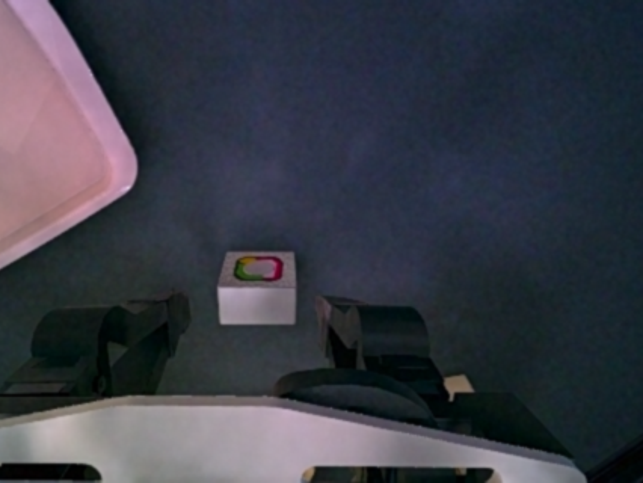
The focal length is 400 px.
the move, not forward, that aims the claw at pixel [523, 112]? Use inches. Roughly is fine. right by 5 inches / up by 4 inches
Before grasping pixel [343, 292], does the gripper need to go left? (yes/no) no
how far pixel [112, 298] from gripper fingers
Use inches. Roughly is fine. 4 inches
